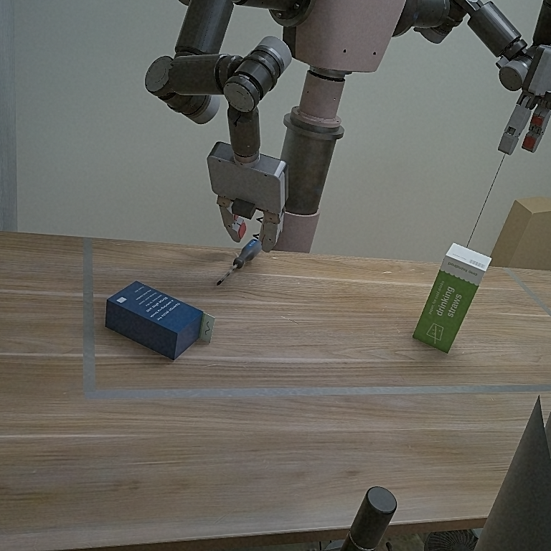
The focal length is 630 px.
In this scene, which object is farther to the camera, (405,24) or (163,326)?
(405,24)

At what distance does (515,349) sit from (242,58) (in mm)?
795

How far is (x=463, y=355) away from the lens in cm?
123.6

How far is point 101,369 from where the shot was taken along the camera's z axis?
3.218 feet

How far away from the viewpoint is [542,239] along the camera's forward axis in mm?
2548

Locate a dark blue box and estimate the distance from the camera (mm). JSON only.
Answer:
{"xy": [176, 333], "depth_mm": 1004}

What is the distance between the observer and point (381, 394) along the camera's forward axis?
1.07 m

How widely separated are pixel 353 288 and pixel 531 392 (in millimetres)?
412

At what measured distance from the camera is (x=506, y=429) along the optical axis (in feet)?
3.50

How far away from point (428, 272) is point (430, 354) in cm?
35.3

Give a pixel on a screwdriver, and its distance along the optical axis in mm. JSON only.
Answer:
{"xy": [252, 250], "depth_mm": 1362}

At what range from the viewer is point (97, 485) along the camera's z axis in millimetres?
797

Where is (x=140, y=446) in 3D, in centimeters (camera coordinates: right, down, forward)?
(-18.6, 23.6, 86.6)

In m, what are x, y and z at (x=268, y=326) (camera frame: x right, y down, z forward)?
(-0.013, 0.095, 1.180)

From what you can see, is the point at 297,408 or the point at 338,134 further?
the point at 338,134

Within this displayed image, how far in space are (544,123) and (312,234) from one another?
682 millimetres

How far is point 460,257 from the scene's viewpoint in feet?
3.75

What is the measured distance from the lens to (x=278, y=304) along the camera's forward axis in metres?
1.25

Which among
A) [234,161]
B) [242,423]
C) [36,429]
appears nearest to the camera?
[36,429]
